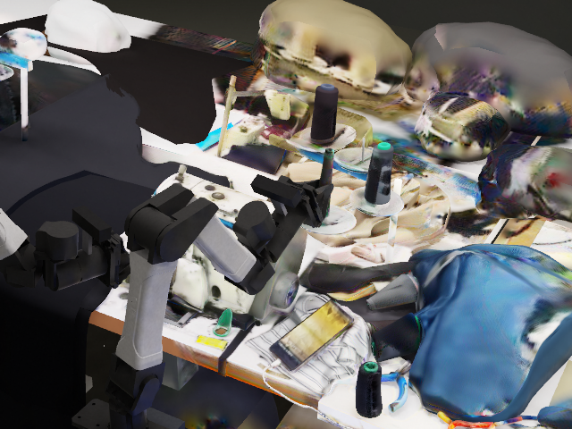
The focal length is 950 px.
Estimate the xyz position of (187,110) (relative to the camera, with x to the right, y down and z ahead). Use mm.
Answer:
(-289, -305, 2768)

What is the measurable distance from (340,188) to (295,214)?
25.58 inches

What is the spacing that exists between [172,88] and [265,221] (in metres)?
1.334

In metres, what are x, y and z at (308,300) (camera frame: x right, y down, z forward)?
(0.045, 0.172, 1.885)

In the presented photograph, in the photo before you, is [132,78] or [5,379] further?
[132,78]

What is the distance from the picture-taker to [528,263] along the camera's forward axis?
2018 mm

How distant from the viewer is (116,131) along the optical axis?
2.544m

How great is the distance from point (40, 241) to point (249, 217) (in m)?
0.373

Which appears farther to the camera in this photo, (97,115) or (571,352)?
(97,115)

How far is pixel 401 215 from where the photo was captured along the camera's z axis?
2265 mm

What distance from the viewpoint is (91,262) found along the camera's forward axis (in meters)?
1.727

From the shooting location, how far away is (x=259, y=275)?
1.674 metres

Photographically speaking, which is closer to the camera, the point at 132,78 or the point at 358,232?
the point at 358,232

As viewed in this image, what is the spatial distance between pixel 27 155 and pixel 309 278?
0.823 meters

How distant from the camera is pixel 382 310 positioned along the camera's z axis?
1975 millimetres

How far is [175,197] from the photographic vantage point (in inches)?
59.84

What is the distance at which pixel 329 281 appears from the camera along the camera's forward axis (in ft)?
6.653
